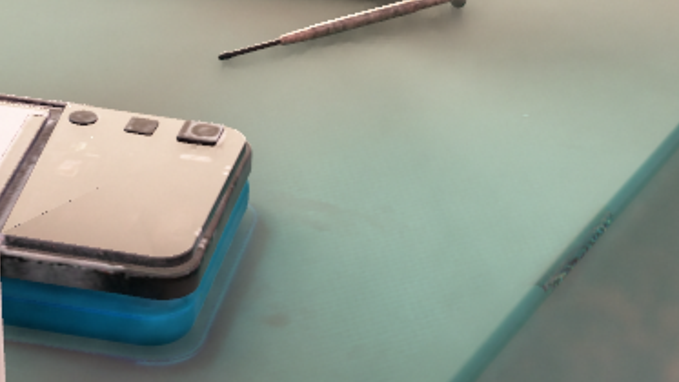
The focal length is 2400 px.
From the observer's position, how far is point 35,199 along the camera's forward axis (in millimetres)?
552

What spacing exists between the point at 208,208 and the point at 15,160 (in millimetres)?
50

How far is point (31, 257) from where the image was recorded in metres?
0.54

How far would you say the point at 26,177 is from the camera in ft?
1.86

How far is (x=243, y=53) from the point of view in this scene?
0.68m

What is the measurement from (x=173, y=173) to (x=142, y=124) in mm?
25

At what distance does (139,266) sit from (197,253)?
0.57 inches

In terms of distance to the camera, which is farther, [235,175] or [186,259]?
[235,175]

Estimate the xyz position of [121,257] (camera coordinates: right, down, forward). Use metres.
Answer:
(-0.049, 0.015, 0.534)

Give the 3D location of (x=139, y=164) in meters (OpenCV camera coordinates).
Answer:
(-0.048, -0.006, 0.570)

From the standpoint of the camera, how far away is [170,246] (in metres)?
0.54

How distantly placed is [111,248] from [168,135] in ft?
0.18

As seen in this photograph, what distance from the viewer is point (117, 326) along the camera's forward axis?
21.15 inches

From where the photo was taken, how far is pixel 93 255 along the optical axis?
535mm

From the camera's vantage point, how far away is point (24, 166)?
57.1 cm

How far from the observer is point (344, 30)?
0.69 metres

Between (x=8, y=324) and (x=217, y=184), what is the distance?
0.197 feet

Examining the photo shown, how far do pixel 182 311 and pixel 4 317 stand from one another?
0.04 m

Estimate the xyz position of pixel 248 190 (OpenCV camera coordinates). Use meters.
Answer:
(-0.022, 0.000, 0.592)

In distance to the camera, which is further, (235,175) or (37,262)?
(235,175)
